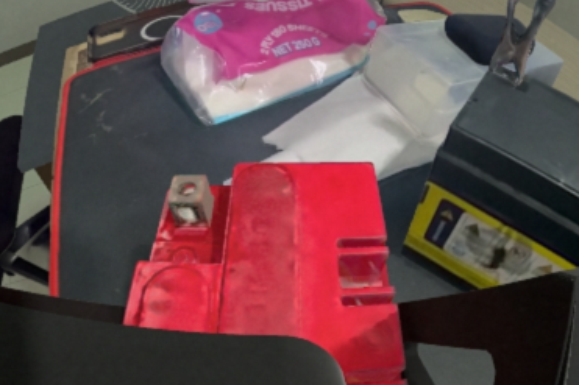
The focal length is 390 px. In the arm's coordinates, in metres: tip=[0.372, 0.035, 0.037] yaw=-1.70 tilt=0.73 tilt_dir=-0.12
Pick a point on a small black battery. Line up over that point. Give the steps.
Small black battery: pixel (545, 153)
Where the gripper would land: (274, 374)
Offset right in the image ≈ 0.099 m
Offset up in the image ≈ 0.047 m
Image right, in the arm's axes = (cos(yaw), sin(yaw)) = (cos(-1.70), sin(-1.70)) = (-0.129, -0.992)
Image up, in the arm's axes = (-sin(yaw), cos(yaw)) = (0.992, -0.129)
Move = offset right × image right + offset up × image up = 0.099 × (-0.129, -0.992) + 0.047 × (0.992, -0.129) = (0.034, -0.104) m
New position = tip + move = (0.372, 0.035) + (0.034, -0.104) = (0.406, -0.069) m
Length of the move = √(0.034² + (-0.104)²) = 0.109 m
Already lined up (within 0.02 m)? 0.109 ≥ 0.02, so no
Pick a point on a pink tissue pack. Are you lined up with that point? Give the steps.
Pink tissue pack: pixel (273, 50)
Where the gripper would land: (274, 374)
Offset right in the image ≈ -0.005 m
Offset up in the image ≈ 0.212 m
Image right, in the arm's axes = (cos(yaw), sin(yaw)) = (cos(-1.70), sin(-1.70)) = (-0.129, -0.992)
Image up, in the arm's axes = (-sin(yaw), cos(yaw)) = (0.992, -0.129)
Move = offset right × image right + offset up × image up = -0.005 × (-0.129, -0.992) + 0.212 × (0.992, -0.129) = (0.211, -0.022) m
New position = tip + move = (0.372, 0.035) + (0.211, -0.022) = (0.583, 0.013) m
Length of the move = √(0.211² + (-0.022)²) = 0.212 m
Lined up (within 0.02 m)? 0.212 ≥ 0.02, so no
